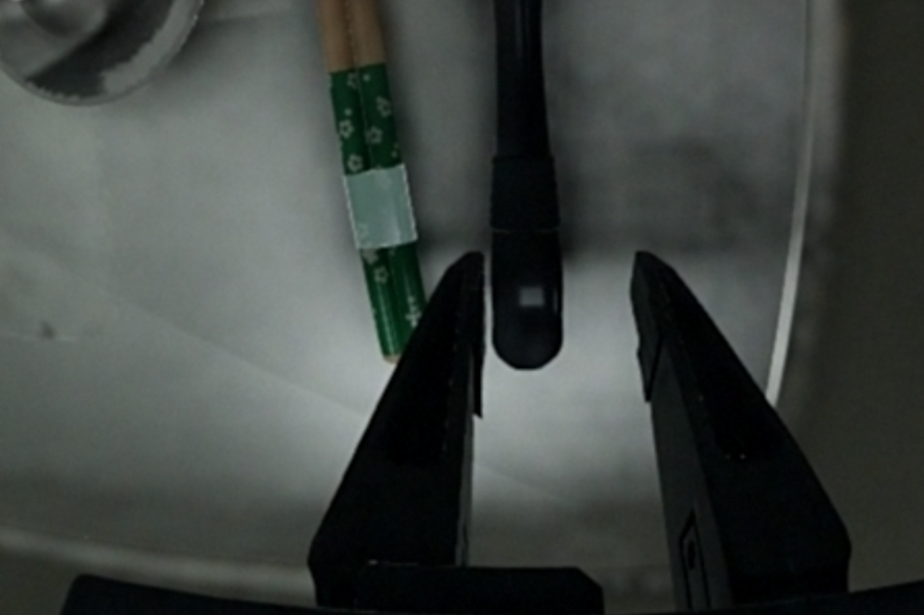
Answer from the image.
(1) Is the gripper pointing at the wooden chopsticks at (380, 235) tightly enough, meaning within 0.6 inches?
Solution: No.
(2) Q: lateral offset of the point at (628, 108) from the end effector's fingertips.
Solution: Right 0.7 inches.
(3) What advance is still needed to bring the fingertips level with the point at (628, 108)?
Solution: 1.9 inches.
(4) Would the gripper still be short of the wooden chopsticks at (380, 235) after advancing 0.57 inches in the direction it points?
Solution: Yes.
